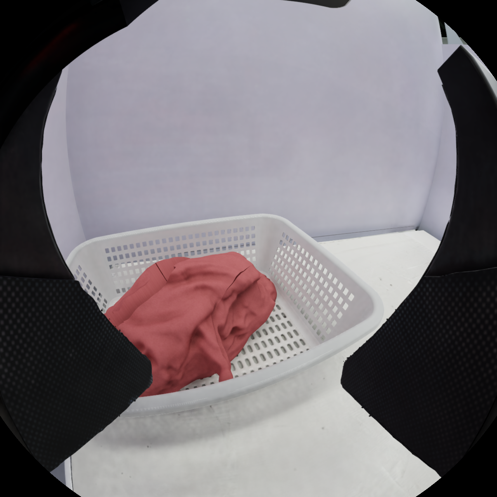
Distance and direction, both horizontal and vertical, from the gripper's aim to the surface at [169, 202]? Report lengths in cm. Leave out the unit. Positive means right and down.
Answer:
[-15.3, -17.9]
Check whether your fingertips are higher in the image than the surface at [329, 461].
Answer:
yes
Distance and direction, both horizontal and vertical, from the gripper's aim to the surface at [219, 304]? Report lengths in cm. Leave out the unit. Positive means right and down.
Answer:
[-2.8, -1.1]
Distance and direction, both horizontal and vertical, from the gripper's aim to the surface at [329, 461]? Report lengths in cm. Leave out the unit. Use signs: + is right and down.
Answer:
[+8.2, +15.9]
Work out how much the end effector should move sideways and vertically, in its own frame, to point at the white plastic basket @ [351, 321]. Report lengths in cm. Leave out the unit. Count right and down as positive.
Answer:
[+11.6, +1.5]
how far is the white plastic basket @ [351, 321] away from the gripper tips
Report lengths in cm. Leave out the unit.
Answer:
17.4
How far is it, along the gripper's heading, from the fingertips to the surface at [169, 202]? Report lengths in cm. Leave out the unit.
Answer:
27.7
